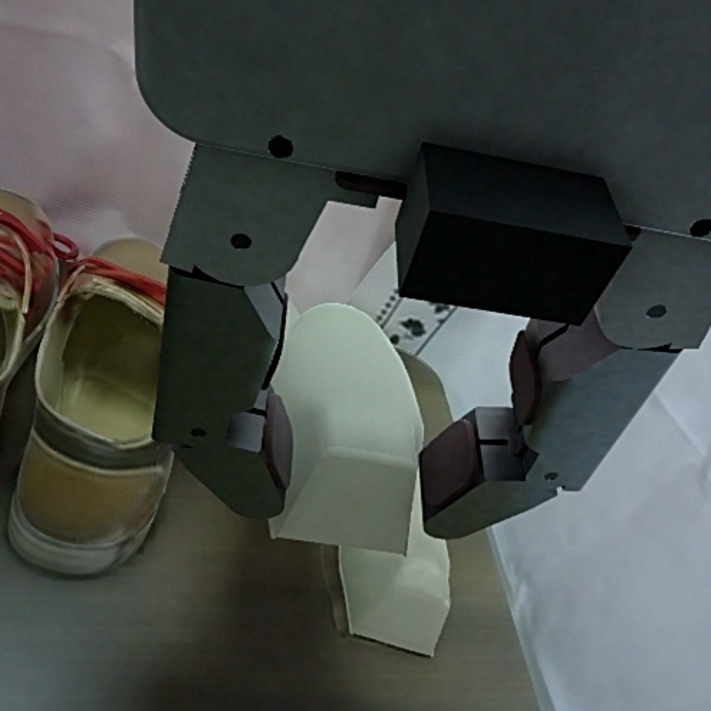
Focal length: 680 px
For the log: distance between the brown shoe at x=102, y=354 and the spot at pixel x=599, y=170?
Options: 38.6 cm | 21.9 cm
Answer: 38.6 cm
distance from camera to the brown shoe at x=102, y=354?
Options: 45.8 cm | 30.7 cm | 20.6 cm | 13.8 cm
Answer: 45.8 cm
Where along the depth axis is the spot at pixel x=410, y=395, counting from the camera?
Options: 14.3 cm | 30.6 cm
Answer: 30.6 cm
What's the 3D distance the spot at pixel x=140, y=20 to the spot at pixel x=516, y=125?
Options: 7.3 cm | 1.4 cm | 2.5 cm | 4.2 cm
Answer: 7.3 cm
How far into the scene is the spot at pixel x=140, y=20, counting from the camera?
Options: 25.9 cm | 12.1 cm | 8.3 cm | 17.7 cm
Answer: 12.1 cm
